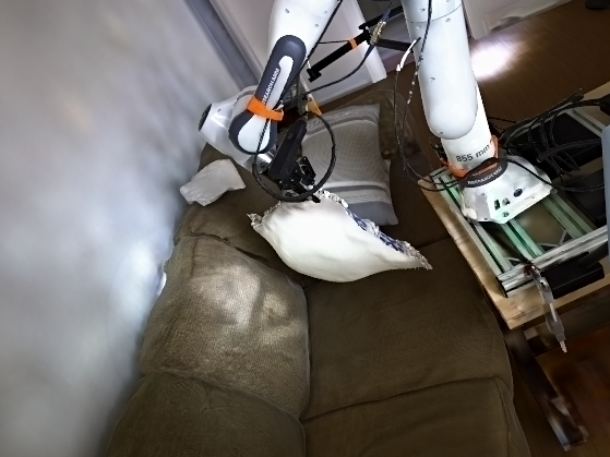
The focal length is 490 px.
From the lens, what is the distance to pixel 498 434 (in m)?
1.129

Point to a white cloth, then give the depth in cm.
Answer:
(200, 189), 185.2 cm

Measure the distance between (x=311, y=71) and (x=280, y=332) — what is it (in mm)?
815

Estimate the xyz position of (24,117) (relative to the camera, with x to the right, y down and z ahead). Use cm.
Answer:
(-81.1, -32.4, 143.6)

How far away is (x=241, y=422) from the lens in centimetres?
123.6

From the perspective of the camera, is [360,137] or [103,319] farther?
[360,137]

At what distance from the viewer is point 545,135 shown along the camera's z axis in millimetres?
1295

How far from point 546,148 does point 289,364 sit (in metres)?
0.935

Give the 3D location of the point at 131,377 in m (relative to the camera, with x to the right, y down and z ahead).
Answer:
(-0.507, 0.436, 1.470)

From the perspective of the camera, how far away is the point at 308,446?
4.630 ft

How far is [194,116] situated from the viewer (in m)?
2.460

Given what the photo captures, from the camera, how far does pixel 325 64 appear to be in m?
1.525

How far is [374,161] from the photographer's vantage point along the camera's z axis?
6.022 feet

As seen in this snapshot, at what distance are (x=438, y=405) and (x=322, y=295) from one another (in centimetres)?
63.3

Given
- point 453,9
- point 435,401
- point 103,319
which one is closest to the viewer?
point 453,9

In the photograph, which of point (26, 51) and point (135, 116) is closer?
point (26, 51)

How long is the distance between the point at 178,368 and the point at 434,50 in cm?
101.8

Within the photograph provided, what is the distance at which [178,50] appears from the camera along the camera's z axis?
2.554 m
